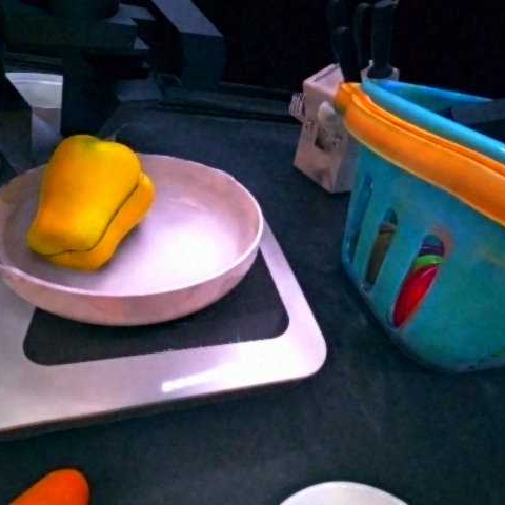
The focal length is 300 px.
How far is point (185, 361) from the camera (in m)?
0.12
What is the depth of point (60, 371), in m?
0.11
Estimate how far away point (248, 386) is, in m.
0.12
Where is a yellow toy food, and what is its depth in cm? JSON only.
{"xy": [79, 186], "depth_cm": 12.7}
